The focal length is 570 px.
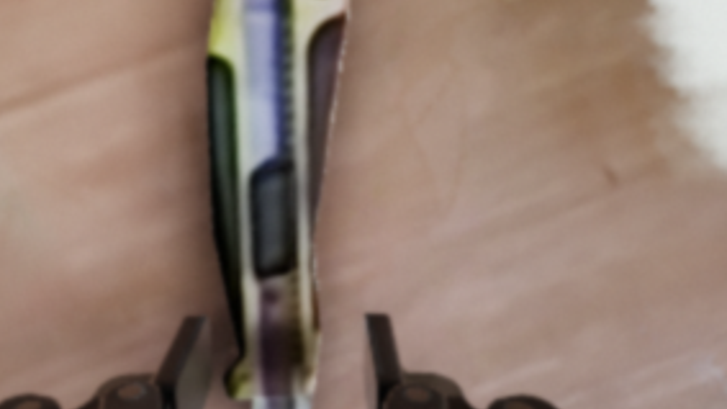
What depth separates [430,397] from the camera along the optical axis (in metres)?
0.117

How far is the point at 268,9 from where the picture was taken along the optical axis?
138mm

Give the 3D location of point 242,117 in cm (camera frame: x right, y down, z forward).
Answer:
(-3.2, -2.3, 14.4)

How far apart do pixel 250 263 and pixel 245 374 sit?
3.4 centimetres

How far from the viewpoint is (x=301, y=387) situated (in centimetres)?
16.9

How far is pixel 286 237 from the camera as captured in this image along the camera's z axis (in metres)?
0.153

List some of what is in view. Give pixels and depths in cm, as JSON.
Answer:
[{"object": "yellow black utility knife", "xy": [260, 47], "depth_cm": 14.0}]

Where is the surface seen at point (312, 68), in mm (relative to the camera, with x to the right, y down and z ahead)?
(-14, -36, 145)

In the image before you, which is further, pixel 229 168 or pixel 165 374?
pixel 229 168

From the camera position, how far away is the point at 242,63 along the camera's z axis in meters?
0.140

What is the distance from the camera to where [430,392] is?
0.389ft

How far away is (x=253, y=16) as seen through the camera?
13.8 cm

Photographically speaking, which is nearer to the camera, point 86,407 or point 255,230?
point 86,407

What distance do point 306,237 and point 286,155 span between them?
0.079ft

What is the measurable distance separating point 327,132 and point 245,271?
4.5 centimetres

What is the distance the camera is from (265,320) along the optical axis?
0.529 feet

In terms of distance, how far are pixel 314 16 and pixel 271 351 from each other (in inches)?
3.70

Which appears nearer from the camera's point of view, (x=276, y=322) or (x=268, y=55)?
(x=268, y=55)
